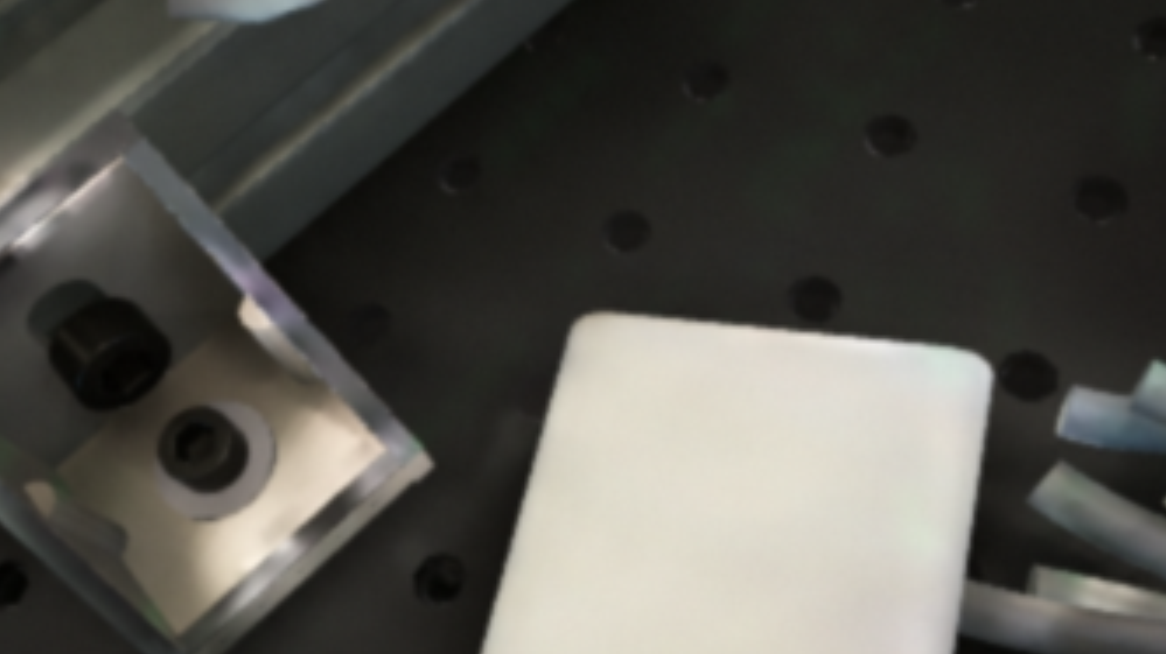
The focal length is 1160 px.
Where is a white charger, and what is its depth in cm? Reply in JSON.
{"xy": [663, 522], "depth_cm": 11.2}
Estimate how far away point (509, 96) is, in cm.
16.4
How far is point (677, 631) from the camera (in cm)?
10.8
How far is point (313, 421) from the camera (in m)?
0.143
